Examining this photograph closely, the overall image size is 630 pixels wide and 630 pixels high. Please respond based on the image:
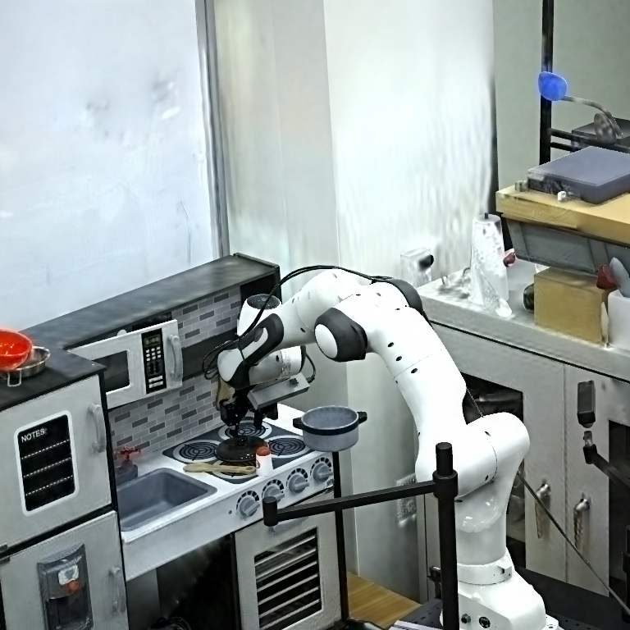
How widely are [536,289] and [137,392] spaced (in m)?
0.894

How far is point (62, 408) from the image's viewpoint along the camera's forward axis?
3.995 meters

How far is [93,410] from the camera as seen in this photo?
4.024 meters

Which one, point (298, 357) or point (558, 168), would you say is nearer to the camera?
point (298, 357)

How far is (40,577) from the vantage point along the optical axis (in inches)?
159.15

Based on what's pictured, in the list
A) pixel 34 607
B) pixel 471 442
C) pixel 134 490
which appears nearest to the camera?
pixel 471 442

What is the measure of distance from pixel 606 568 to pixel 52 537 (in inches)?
50.17

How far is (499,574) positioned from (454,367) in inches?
15.26

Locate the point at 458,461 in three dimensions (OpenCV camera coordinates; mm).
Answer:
(253, 259, 3716)

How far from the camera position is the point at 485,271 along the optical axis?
4658mm

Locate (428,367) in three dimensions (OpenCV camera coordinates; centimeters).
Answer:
(20.4, 9.3, 377.8)

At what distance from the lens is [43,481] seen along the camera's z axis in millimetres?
4004

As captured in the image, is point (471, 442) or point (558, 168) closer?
point (471, 442)

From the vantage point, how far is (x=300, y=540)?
14.967ft

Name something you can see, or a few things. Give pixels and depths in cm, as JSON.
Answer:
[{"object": "carton", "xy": [588, 304], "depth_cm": 442.3}, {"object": "grey bin", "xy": [552, 245], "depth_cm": 448.7}, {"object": "blue-grey case", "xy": [608, 171], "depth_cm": 448.3}, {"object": "black pot lid", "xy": [227, 452], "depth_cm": 448.0}, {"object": "yellow-brown flat slab", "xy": [598, 221], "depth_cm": 435.8}]

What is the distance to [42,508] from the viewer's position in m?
4.016

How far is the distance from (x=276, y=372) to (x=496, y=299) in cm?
62.9

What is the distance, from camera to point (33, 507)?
4.001m
